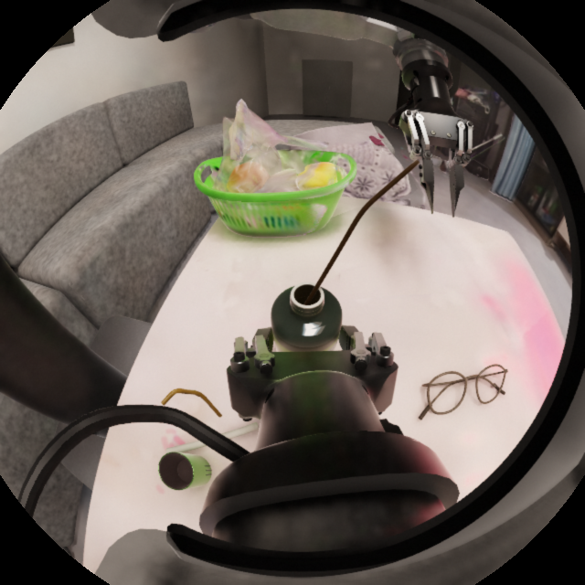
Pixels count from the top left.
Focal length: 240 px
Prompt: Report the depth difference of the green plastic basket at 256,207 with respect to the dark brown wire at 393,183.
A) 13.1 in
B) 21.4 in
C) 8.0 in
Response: C

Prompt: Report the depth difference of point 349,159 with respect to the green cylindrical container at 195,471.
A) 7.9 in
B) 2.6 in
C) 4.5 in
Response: A

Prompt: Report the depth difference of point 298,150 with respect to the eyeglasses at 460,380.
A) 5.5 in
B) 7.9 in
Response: B

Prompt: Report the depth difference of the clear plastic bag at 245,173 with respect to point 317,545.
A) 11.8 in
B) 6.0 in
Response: A

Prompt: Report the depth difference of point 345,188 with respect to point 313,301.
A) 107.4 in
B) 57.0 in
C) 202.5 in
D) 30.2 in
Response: D

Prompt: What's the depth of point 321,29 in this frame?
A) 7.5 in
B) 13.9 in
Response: A

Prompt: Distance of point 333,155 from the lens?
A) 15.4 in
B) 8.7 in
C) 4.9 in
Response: A

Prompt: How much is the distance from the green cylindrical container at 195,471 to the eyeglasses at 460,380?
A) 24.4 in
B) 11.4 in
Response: B

